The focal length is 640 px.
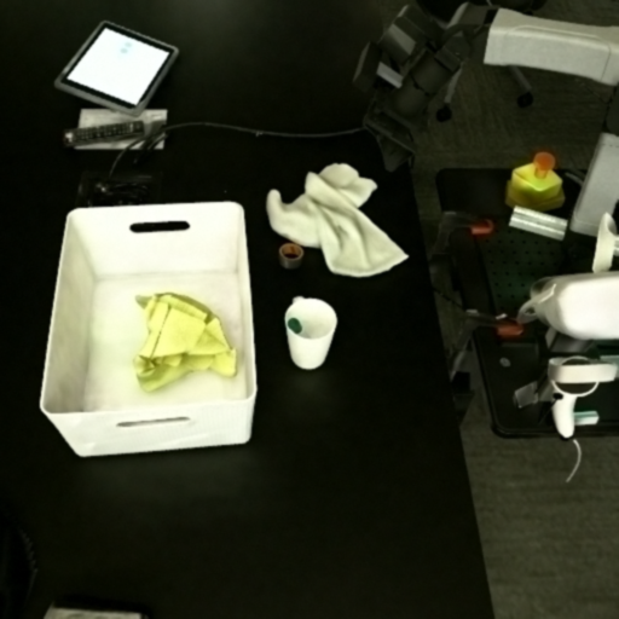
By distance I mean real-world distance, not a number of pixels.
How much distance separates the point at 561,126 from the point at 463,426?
5.012ft

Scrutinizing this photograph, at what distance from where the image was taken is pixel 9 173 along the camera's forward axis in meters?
1.33

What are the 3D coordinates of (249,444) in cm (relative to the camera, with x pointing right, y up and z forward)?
(-9.4, -21.1, 99.6)

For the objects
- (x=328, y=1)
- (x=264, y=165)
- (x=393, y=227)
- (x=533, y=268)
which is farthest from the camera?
(x=328, y=1)

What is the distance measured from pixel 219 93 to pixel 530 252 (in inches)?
32.23

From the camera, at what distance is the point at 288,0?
177.8 cm

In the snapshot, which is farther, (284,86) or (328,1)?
(328,1)

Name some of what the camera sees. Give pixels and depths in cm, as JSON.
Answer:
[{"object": "white vr headset", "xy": [586, 308], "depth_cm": 85.2}, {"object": "remote control", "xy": [71, 140], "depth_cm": 136.7}, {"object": "yellow cloth", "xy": [175, 324], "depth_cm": 94.9}, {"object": "light grey cloth", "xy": [351, 236], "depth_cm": 122.4}, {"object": "white cup", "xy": [310, 316], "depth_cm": 106.0}, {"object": "tablet", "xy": [122, 86], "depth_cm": 143.6}]

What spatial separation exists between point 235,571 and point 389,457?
286 millimetres

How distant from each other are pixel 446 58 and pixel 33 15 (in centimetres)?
128.0

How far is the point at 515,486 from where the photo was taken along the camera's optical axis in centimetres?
173.5

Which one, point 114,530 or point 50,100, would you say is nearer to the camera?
point 114,530

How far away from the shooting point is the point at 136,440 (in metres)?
0.93

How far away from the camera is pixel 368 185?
1314mm

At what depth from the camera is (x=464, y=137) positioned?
2.61 m

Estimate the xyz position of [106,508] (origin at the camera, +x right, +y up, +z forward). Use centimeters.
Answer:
(-29.6, -29.0, 92.8)

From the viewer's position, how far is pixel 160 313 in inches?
37.15

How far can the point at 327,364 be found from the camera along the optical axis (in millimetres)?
1087
